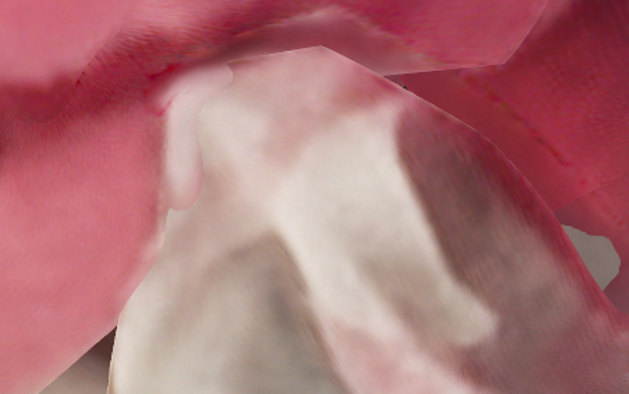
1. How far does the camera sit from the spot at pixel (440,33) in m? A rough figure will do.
roughly 0.12 m
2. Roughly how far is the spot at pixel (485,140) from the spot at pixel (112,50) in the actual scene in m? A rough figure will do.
roughly 0.04 m
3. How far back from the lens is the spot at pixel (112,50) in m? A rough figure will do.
roughly 0.11 m
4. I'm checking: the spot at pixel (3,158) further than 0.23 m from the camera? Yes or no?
no
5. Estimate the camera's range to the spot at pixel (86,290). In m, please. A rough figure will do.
roughly 0.12 m
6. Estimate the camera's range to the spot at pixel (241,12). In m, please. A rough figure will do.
roughly 0.11 m
